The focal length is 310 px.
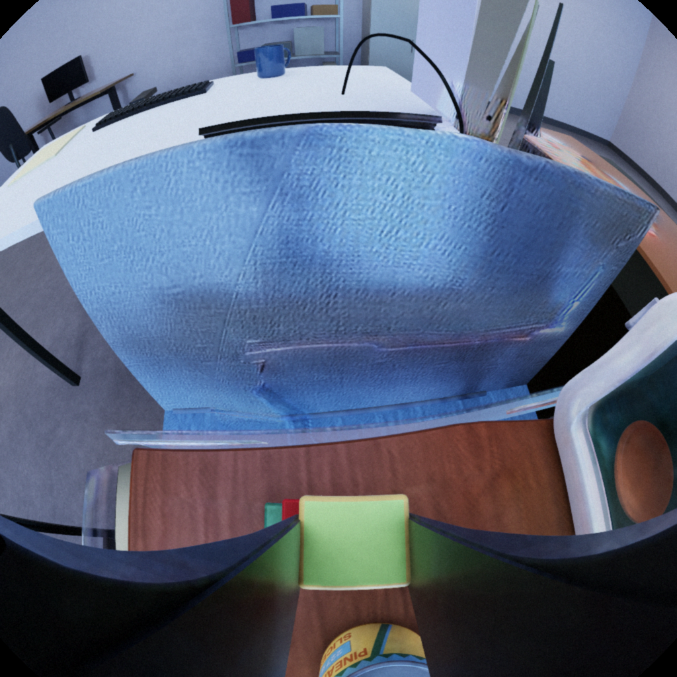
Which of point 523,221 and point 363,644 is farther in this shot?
point 523,221

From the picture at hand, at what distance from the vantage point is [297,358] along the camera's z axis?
0.354 meters

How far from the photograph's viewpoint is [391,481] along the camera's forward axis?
170 millimetres

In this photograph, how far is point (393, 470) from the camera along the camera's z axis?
0.568 ft

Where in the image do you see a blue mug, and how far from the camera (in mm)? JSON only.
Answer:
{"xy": [266, 68], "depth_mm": 595}

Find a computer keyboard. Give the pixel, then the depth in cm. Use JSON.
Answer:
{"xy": [166, 98], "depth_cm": 56.3}

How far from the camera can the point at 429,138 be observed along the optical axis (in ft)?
0.630

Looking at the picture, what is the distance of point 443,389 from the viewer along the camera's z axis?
0.442 meters

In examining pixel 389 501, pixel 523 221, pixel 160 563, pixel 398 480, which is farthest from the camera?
pixel 523 221

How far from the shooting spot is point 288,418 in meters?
0.448

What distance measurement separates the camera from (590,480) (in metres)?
0.135

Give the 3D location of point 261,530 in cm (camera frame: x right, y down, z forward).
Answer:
(-1.6, 4.1, 5.6)

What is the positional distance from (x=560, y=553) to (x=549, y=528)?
0.637ft

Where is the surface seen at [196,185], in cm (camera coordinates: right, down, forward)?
(-11.2, -12.1, 20.8)

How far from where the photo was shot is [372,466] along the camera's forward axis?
0.175 m

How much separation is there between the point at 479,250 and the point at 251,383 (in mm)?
307

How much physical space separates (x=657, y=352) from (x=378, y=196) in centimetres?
21.6

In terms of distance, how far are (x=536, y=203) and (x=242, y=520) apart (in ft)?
1.065
